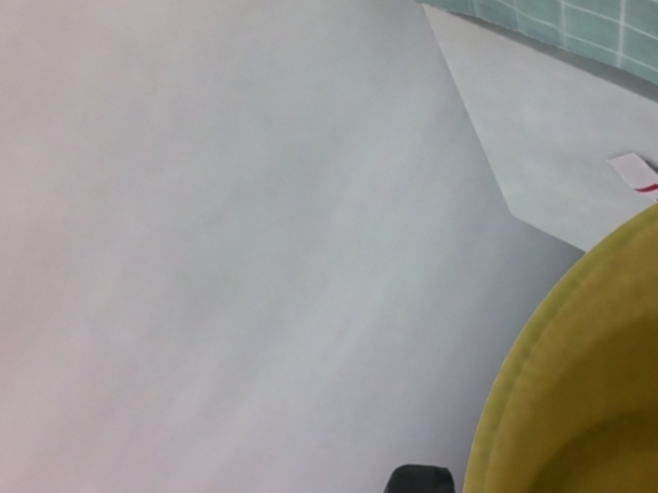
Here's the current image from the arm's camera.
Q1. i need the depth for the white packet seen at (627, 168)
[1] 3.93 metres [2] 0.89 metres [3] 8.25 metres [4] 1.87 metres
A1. [2] 0.89 metres

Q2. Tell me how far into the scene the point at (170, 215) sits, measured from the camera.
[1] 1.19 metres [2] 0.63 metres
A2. [2] 0.63 metres

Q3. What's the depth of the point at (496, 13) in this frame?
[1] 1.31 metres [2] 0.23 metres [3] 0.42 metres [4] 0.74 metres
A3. [4] 0.74 metres

